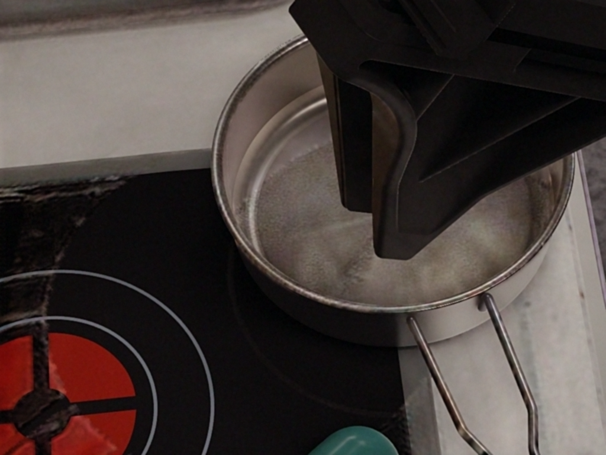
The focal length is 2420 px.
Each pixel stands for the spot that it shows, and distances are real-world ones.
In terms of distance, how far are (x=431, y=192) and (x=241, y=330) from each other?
104 millimetres

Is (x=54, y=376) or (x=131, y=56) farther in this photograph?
(x=131, y=56)

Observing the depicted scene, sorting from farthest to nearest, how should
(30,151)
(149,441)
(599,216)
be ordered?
(599,216) → (30,151) → (149,441)

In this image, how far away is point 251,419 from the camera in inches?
25.33

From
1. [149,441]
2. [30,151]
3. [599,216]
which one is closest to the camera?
[149,441]

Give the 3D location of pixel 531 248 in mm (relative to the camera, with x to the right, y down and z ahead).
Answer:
(60, 5, 635)

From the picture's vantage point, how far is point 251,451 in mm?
638

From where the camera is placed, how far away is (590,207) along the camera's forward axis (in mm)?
640

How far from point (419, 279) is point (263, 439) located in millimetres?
64

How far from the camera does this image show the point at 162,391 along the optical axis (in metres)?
0.649

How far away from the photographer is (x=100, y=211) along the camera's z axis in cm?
68.2

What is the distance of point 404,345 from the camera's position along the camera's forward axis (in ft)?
2.124

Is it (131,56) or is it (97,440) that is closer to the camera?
(97,440)

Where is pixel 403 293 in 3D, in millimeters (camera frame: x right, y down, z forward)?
(28, 18, 661)

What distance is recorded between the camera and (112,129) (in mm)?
702

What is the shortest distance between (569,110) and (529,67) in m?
0.046

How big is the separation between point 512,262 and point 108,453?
0.122m

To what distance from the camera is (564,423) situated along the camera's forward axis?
643 millimetres

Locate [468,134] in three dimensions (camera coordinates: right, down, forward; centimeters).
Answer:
(3.8, -2.1, 55.5)

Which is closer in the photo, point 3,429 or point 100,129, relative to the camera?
point 3,429

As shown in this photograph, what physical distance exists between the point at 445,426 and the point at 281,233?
7.4cm

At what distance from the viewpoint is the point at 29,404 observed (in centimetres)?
64.9
